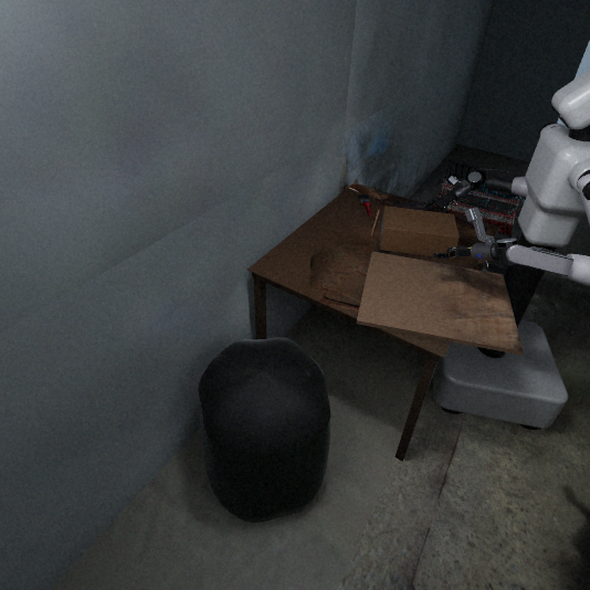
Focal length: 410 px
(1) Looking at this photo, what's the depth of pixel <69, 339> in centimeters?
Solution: 108
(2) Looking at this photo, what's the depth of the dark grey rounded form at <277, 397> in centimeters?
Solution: 134
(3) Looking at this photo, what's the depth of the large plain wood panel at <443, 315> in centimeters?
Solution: 143
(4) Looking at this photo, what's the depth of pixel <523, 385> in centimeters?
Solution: 177
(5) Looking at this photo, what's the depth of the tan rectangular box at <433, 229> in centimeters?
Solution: 167
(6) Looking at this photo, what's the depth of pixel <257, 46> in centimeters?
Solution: 120
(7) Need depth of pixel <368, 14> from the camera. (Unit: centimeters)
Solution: 170
